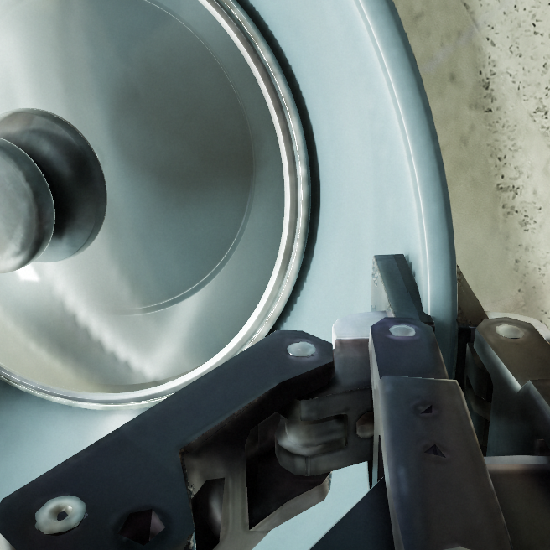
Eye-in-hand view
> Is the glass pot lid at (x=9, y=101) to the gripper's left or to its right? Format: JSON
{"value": "left"}
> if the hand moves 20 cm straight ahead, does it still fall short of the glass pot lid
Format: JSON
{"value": false}
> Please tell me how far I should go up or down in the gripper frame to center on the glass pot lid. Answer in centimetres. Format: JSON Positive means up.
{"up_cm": 3.4}
